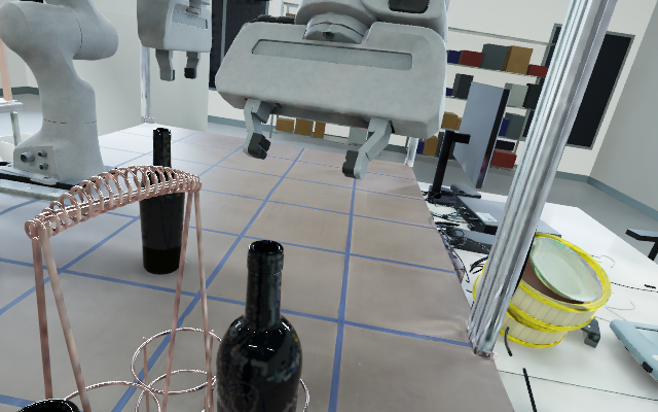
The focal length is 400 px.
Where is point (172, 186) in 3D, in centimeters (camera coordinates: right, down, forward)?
(-9.3, -1.1, 23.6)

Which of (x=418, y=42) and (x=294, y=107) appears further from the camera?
(x=294, y=107)

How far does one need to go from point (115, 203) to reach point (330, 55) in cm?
20.9

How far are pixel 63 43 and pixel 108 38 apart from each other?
11.9 centimetres

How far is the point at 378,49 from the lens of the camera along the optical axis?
12.48 inches

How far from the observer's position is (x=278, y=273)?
0.996 feet

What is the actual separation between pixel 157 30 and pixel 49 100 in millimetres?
523

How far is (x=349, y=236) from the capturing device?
3.173ft

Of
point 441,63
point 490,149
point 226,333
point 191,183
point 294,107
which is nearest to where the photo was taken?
point 191,183

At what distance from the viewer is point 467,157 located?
4.971 feet

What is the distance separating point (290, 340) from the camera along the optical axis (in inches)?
12.65

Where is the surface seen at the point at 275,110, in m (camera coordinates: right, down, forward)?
(-0.049, -0.087, 0.364)

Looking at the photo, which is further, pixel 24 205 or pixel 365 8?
pixel 24 205

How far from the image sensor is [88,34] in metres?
0.90

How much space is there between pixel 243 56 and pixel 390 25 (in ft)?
0.43

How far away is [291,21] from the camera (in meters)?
0.36

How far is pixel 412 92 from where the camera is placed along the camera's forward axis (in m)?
0.30

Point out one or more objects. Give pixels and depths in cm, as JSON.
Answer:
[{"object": "pale green plate", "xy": [576, 273], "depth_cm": 79.8}, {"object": "copper wire rack", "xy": [42, 234], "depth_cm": 17.6}, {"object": "black wine bottle", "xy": [270, 381], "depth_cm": 30.6}, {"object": "steamer", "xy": [535, 310], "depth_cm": 73.0}]
